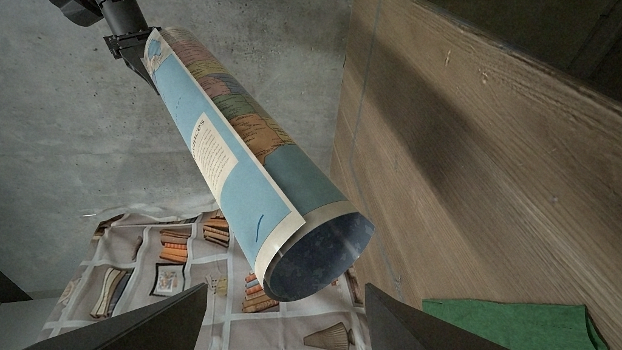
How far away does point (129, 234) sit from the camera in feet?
3.448

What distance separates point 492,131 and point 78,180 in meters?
1.328

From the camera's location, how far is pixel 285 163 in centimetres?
24.6

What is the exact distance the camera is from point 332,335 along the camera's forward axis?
2.618ft

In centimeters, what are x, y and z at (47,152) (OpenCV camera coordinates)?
(-90.9, -7.7, 100.8)

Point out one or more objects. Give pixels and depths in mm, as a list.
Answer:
- patterned tube (220, 122): 275 mm

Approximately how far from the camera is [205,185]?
120.2 cm

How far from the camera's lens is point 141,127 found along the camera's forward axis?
3.273 ft

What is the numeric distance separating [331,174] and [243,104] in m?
0.912

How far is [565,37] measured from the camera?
3.299ft

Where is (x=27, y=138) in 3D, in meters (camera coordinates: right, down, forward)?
(-0.937, -0.119, 0.965)

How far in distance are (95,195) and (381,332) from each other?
4.487 feet

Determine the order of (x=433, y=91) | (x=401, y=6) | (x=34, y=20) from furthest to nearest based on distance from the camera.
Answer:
1. (x=34, y=20)
2. (x=401, y=6)
3. (x=433, y=91)

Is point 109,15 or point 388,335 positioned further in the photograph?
point 109,15

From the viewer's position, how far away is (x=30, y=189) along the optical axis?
1.096 meters

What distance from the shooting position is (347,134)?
94.4cm

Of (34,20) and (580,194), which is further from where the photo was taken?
(34,20)

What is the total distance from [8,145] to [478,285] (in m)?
1.379
